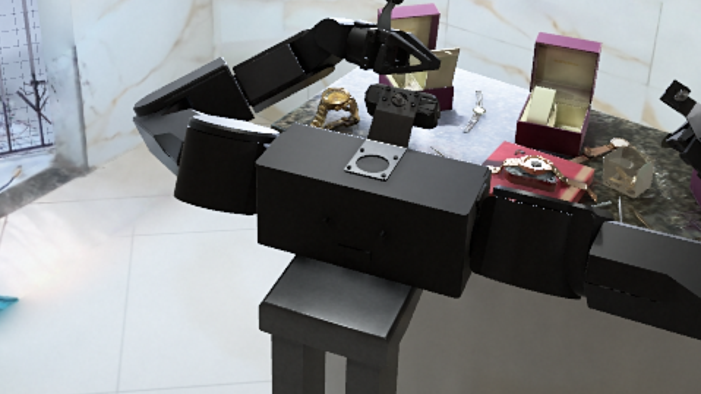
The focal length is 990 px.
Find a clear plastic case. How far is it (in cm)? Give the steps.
Position in the image: (625, 163)
Opposite edges: (603, 159), (651, 181)
Size in the image = √((651 − 603)² + (181 − 159)²) = 53 px
Physical size ≈ 8.7 cm
Distance = focal length × physical size ÷ size in the image = 990 × 8.7 ÷ 53 = 162.5 cm
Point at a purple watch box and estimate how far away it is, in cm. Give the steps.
Position in the image: (558, 54)
Opposite edges: (547, 150), (569, 36)
Size in the image = √((569 − 547)² + (150 − 36)²) = 116 px
Physical size ≈ 20.5 cm
Distance = focal length × physical size ÷ size in the image = 990 × 20.5 ÷ 116 = 175.0 cm
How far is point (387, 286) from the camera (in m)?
1.15
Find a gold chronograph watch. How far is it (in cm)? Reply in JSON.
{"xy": [335, 100], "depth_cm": 172.6}
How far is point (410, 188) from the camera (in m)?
1.13
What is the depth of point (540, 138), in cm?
169.7
